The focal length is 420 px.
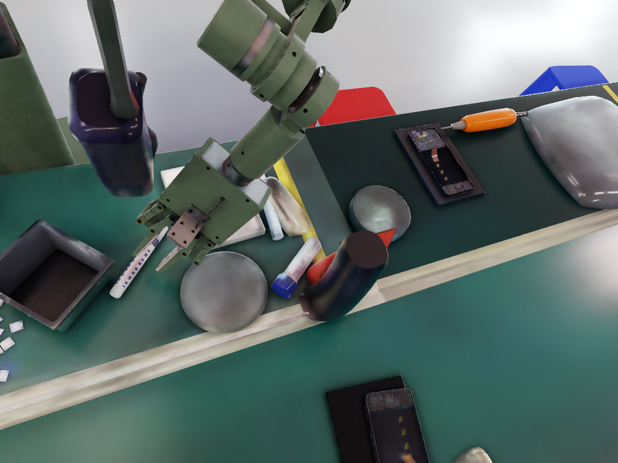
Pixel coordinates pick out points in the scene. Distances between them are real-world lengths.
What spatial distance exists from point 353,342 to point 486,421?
9.11 inches

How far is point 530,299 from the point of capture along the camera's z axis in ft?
2.491

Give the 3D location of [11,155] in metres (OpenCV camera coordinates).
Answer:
(-0.554, -0.141, 0.776)

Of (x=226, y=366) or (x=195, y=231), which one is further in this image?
(x=226, y=366)

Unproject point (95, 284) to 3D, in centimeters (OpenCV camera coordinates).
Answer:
(-28.4, 7.1, 55.4)

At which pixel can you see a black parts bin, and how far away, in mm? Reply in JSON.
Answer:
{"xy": [64, 275], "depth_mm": 604}

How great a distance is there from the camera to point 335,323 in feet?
2.164

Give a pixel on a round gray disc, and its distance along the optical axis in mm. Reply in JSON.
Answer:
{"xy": [243, 288], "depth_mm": 626}

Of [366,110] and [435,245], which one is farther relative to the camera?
[366,110]

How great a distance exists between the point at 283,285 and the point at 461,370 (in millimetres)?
317

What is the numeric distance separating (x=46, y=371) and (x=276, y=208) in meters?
0.401

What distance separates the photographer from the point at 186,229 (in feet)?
1.601

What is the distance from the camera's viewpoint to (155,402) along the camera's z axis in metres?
0.553

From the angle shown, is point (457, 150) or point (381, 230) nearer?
point (381, 230)

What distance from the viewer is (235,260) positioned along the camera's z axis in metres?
0.650

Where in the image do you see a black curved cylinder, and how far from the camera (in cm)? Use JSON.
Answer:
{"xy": [337, 281], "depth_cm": 54.9}

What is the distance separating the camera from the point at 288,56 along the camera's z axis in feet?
1.109

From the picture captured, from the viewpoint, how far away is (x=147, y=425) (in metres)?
0.538

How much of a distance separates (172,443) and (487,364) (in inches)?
19.34

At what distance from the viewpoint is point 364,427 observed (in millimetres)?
585
